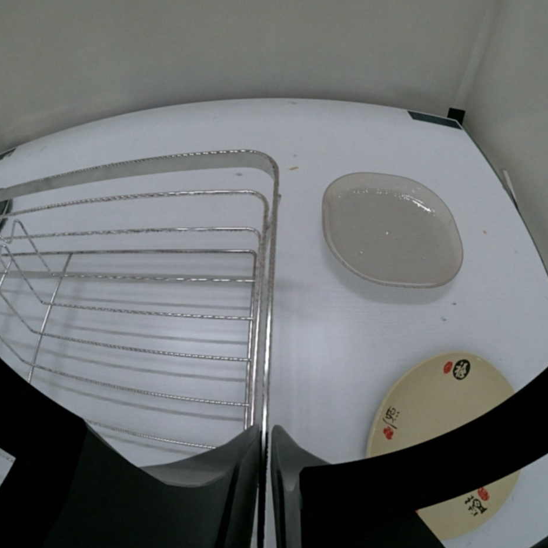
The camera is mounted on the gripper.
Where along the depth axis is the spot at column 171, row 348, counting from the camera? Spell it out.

two hundred twenty millimetres

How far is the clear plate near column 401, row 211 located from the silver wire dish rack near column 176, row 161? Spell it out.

two hundred thirty-six millimetres

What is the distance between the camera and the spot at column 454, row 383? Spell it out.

one hundred ninety-three millimetres

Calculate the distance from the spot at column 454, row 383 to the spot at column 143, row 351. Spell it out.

two hundred forty-seven millimetres

